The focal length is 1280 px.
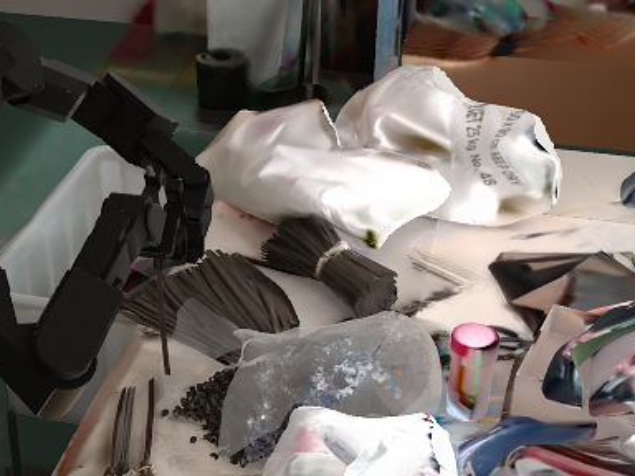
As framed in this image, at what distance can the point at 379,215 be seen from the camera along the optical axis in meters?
2.592

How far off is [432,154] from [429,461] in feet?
3.794

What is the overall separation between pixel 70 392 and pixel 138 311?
2.750ft

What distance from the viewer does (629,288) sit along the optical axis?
8.370 ft

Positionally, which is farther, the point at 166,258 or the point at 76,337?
the point at 166,258

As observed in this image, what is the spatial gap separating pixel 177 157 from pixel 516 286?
751mm

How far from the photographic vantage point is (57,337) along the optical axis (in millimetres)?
1624

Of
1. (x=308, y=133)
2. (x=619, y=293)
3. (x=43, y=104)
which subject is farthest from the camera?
(x=308, y=133)

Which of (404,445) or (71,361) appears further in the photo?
(404,445)

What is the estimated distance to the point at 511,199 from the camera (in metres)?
2.757

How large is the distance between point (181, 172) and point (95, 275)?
20.92 inches

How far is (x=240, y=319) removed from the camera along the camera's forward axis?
2.397m

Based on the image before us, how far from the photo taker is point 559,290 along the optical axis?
8.327 ft

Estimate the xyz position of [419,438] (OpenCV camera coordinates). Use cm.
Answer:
(14.0, 27.6, 176.4)

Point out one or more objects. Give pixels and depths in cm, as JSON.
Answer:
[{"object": "large white sack", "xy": [306, 146], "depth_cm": 274.1}]

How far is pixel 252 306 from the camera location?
240.6 centimetres

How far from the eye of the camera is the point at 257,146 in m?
2.817

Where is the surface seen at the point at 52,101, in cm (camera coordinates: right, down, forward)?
(-44.7, -23.0, 215.6)
